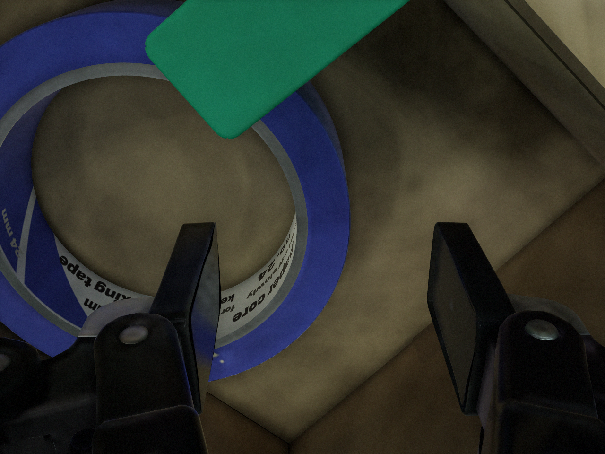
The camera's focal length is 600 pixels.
Is it the case that the spot at x=51, y=304 lies farther from the camera than the spot at x=262, y=17?
Answer:
Yep
What distance is the spot at x=425, y=235 from the camera at? (Unit: cm) Use a full sentence.
Answer:
Looking through the camera, the spot at x=425, y=235 is about 18 centimetres away.
How far away from the viewer does the spot at x=29, y=263 sit? (Unit: cm) Use a full sentence.
Answer:
The spot at x=29, y=263 appears at a camera distance of 16 centimetres.
Which has more distance from the camera: the spot at x=484, y=314 or the spot at x=604, y=312? Use a full sentence.
Answer:
For the spot at x=604, y=312 versus the spot at x=484, y=314, the deeper object is the spot at x=604, y=312.
Distance between the spot at x=262, y=17 and the spot at x=484, y=314 please
(Unit: cm) Use a full sentence.
Answer:
The distance separating the spot at x=262, y=17 and the spot at x=484, y=314 is roughly 6 centimetres.
How far is the spot at x=51, y=304 away from the spot at x=248, y=362? (Unit: cm) Use a full sentence.
Answer:
The actual distance between the spot at x=51, y=304 and the spot at x=248, y=362 is close to 6 centimetres.
